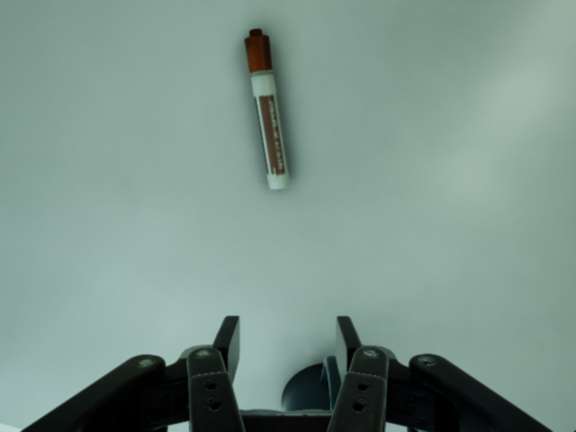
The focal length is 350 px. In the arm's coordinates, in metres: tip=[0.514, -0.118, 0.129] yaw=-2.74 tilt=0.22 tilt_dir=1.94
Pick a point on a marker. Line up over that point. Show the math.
Marker: pixel (263, 88)
Where the gripper would land: (289, 226)
Offset right in the picture ≈ -0.019 m
Offset up in the picture ≈ 0.118 m
Picture right, in the arm's axes = (cos(yaw), sin(yaw)) = (cos(-2.74), sin(-2.74)) = (-0.920, -0.391)
Picture up, in the arm's axes = (-sin(yaw), cos(yaw)) = (0.391, -0.920)
Move = offset right × picture right + offset up × picture up = -0.019 × (-0.920, -0.391) + 0.118 × (0.391, -0.920) = (0.064, -0.101) m
Target = tip + move = (0.514, -0.118) + (0.064, -0.101) = (0.578, -0.219) m
Distance to move = √(0.064² + (-0.101)²) = 0.120 m
Lined up already (within 0.02 m)? 0.120 ≥ 0.02, so no
